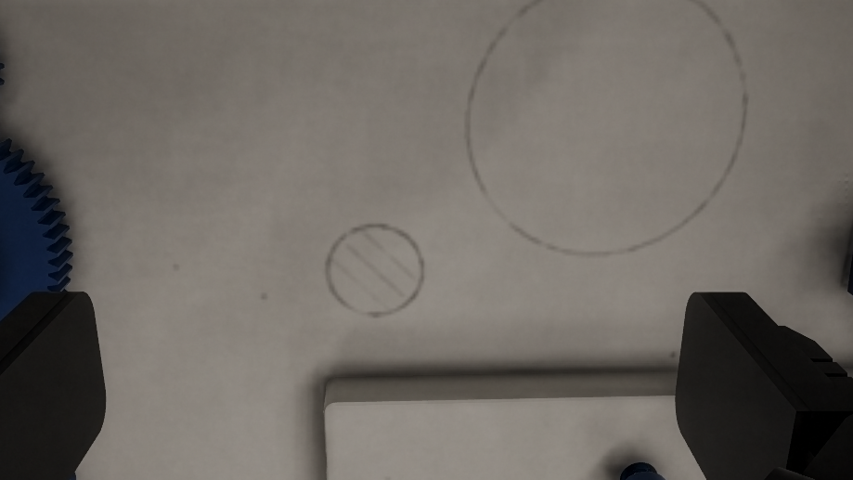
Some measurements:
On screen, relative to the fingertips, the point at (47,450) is lower.
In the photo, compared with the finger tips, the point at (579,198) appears higher.
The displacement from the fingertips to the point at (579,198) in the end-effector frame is 42 mm to the right, 2 mm up and 73 mm forward.
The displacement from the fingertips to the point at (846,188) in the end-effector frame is 103 mm to the right, 3 mm up and 75 mm forward.
